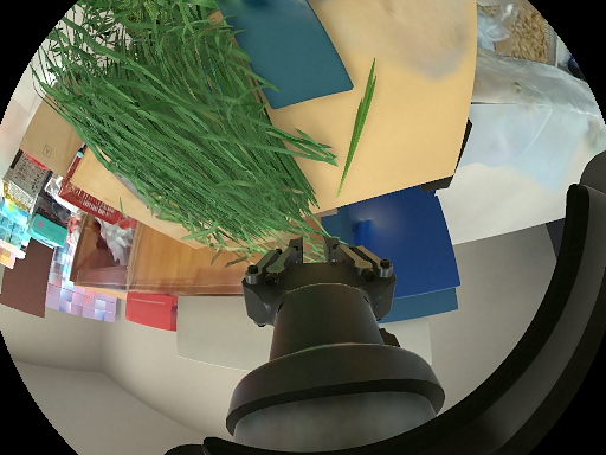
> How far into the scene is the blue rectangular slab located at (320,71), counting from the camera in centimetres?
approximately 15.7 centimetres
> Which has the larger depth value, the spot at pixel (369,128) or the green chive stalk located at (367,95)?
the spot at pixel (369,128)
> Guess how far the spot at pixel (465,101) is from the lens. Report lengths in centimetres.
approximately 17.6 centimetres
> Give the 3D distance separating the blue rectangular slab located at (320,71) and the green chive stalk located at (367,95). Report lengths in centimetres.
approximately 5.8 centimetres
